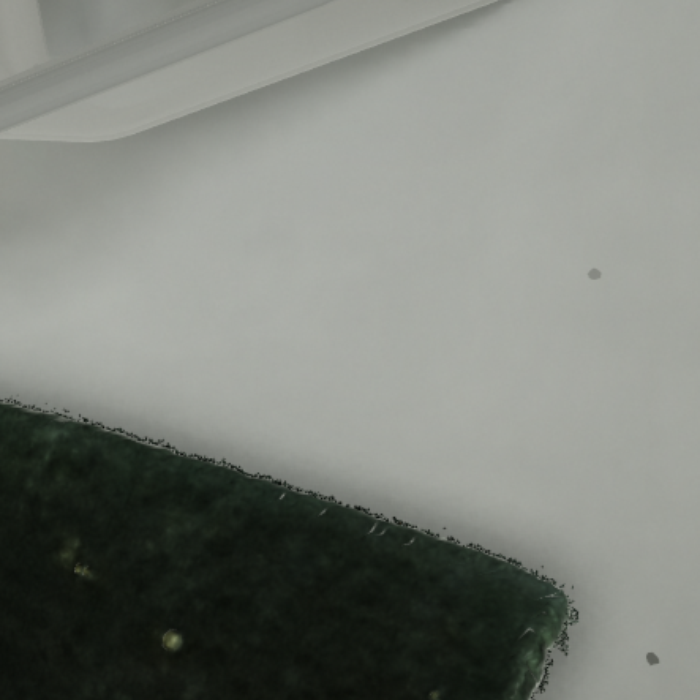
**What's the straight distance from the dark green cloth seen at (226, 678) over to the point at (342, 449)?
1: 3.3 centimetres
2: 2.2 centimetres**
1

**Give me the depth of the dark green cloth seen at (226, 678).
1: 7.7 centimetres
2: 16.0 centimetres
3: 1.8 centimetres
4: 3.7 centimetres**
2

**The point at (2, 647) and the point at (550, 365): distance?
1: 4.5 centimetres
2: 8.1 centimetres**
2

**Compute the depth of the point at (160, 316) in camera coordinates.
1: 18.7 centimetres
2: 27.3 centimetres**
1

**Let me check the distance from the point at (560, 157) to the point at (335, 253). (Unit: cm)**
3.1 centimetres

